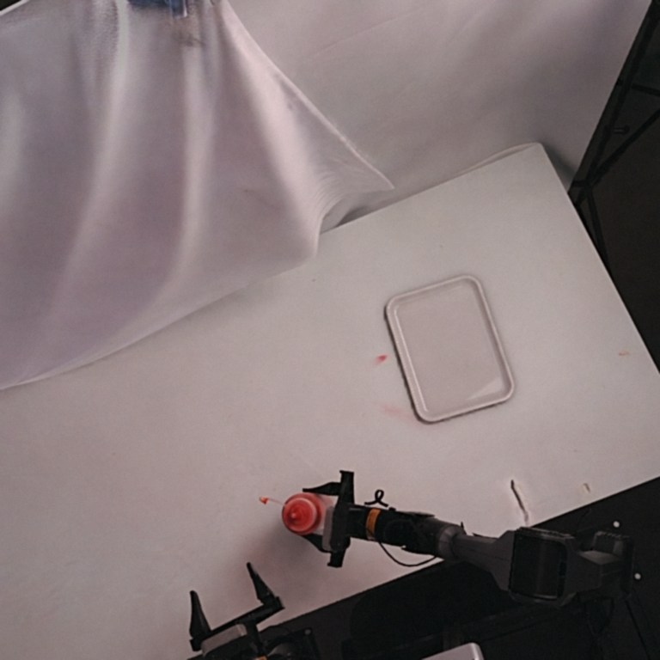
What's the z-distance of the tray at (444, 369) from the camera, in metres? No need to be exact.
Looks like 1.5 meters.
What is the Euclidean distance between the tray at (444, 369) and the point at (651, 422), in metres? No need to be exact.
Close to 0.4 meters.
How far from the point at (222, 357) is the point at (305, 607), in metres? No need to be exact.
Close to 0.5 meters.
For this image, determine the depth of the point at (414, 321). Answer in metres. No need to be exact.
I'd say 1.5 meters.
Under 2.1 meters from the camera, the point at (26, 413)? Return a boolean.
True
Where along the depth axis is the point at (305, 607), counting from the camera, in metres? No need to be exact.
That's 1.4 meters.
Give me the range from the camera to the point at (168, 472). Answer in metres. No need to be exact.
That's 1.5 meters.
